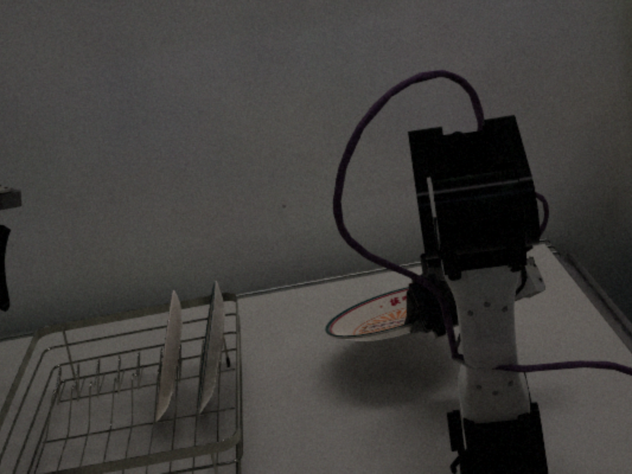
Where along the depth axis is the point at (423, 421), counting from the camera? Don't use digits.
one hundred twenty-two centimetres
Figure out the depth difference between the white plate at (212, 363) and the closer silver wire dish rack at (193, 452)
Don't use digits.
seventeen centimetres
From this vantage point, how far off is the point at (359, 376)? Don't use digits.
one hundred thirty-five centimetres
